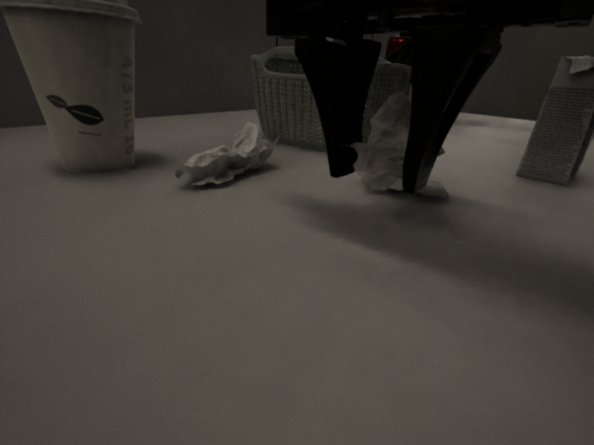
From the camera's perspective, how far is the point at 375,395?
10.1cm

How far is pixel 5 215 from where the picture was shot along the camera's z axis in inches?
7.74

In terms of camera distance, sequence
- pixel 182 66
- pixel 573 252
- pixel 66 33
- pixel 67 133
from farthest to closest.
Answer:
1. pixel 182 66
2. pixel 67 133
3. pixel 66 33
4. pixel 573 252

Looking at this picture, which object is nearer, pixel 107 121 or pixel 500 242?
pixel 500 242

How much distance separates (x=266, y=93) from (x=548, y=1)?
11.85 inches

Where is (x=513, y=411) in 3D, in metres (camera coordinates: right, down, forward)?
(0.062, 0.054, 0.099)

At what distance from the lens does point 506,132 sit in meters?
0.61

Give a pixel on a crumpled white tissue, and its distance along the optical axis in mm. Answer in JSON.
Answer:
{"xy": [243, 154], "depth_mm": 281}

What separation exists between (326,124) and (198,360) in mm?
128

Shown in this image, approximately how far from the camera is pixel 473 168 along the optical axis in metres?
0.36

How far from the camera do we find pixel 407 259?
176 millimetres

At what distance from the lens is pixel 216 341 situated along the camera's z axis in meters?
0.12

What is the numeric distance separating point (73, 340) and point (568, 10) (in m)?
0.20

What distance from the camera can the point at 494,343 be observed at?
12.4 cm

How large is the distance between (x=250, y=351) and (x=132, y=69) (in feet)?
0.83

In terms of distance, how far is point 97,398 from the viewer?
96 millimetres

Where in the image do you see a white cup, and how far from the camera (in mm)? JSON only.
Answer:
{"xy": [87, 45], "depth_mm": 233}

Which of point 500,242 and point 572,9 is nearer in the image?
point 572,9

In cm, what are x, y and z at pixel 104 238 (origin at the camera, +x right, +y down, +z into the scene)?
(-10.0, 0.8, 17.9)
